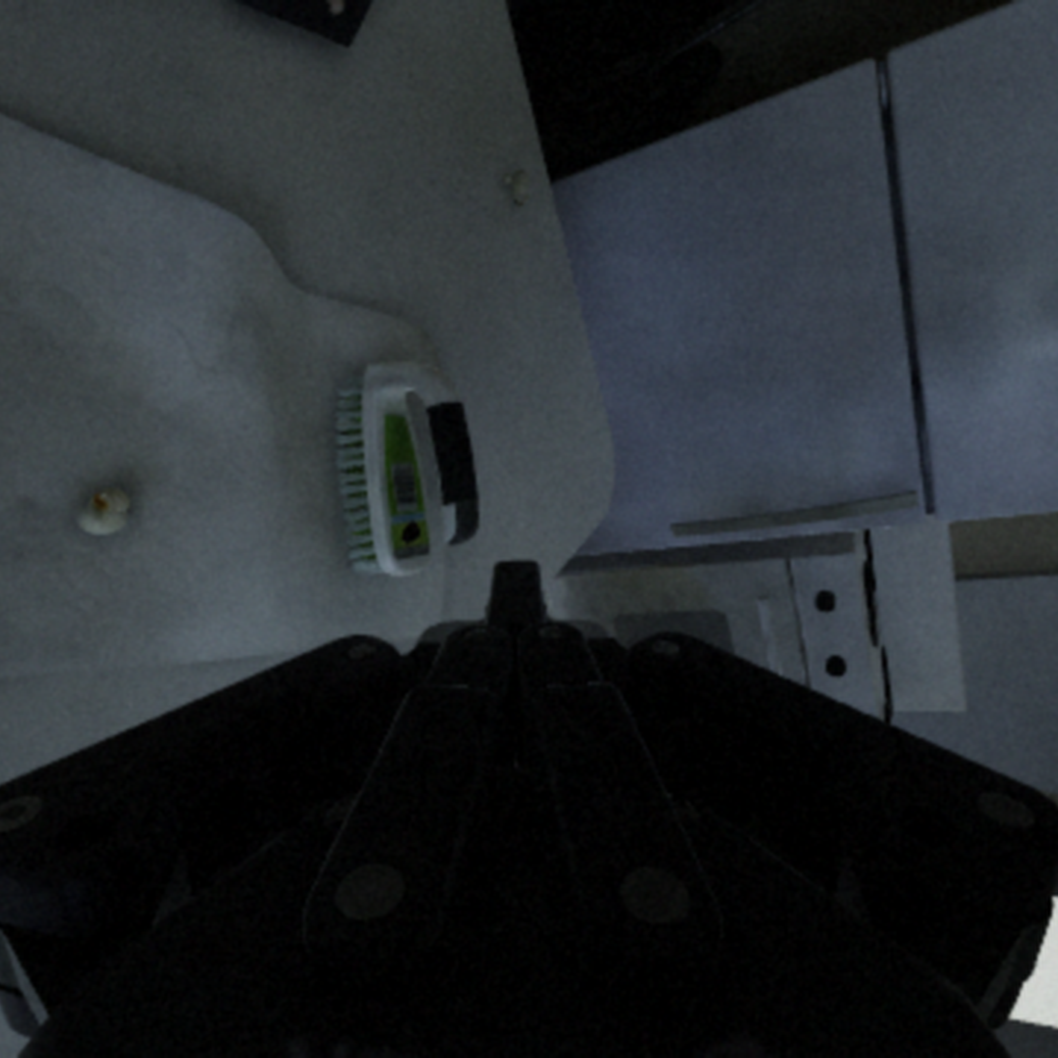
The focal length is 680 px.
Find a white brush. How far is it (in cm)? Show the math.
Location: (389, 489)
Endpoints: (394, 362), (417, 572)
Size in the image = sqrt((417 - 394)^2 + (572 - 362)^2) = 211 px
Real size: about 10.4 cm
Depth = focal length * real size / size in the image = 680 * 10.4 / 211 = 33.5 cm
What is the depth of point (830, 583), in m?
1.31
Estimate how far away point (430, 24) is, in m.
0.47
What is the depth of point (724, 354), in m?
1.18
